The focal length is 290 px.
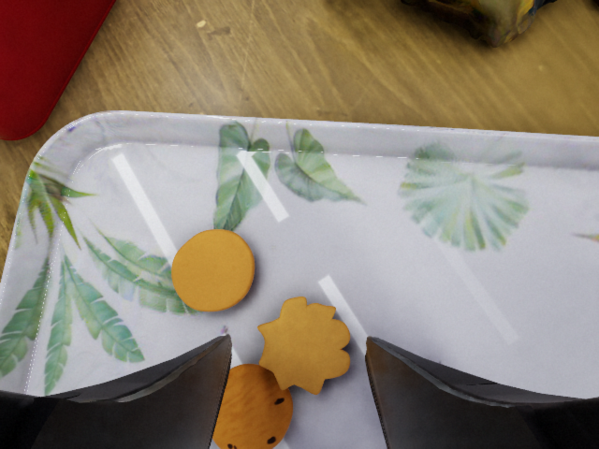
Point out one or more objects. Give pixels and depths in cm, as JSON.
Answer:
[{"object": "smooth round cookie", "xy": [206, 257], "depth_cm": 15.0}]

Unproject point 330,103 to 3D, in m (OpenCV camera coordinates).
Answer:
(0.020, -0.076, 0.180)

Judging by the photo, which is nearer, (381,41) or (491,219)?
(491,219)

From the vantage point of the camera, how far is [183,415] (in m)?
0.07

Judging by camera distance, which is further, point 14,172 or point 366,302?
point 14,172

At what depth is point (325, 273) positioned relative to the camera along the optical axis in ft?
0.52

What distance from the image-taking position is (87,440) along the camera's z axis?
4.0cm

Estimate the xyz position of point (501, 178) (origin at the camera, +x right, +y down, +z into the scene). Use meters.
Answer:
(0.115, -0.026, 0.163)

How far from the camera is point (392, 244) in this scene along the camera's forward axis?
159mm

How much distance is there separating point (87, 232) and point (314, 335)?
13.9 cm

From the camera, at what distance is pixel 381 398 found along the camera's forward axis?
103mm

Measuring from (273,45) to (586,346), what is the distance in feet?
0.81

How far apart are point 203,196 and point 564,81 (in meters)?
0.23

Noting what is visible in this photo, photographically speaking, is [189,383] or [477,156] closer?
[189,383]

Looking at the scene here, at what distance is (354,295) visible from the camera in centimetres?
15.5

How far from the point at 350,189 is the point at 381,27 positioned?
0.11 metres

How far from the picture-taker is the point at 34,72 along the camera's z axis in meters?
0.16

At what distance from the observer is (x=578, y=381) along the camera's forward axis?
146 mm
